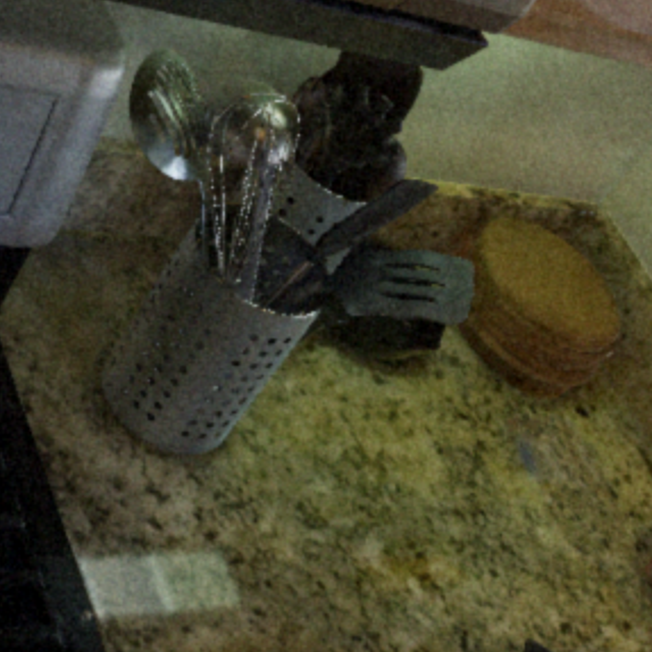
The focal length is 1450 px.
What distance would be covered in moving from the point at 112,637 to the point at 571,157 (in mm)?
802

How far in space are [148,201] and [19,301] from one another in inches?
6.82

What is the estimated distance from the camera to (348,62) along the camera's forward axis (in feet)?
3.949

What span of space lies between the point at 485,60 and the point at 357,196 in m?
0.236

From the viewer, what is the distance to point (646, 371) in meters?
1.594

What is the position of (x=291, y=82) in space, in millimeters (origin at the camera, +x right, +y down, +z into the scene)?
(-31, -221, 1318)

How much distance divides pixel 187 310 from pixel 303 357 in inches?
11.05

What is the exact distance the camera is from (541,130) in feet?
5.013

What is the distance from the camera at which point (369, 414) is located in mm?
1364

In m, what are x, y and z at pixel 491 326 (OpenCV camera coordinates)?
(0.170, 0.000, 1.498)

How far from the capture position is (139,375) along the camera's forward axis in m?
1.154

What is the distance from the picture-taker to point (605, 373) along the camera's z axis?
1633 millimetres

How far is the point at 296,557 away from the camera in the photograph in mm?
1188

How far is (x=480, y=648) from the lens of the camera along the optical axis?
4.031ft
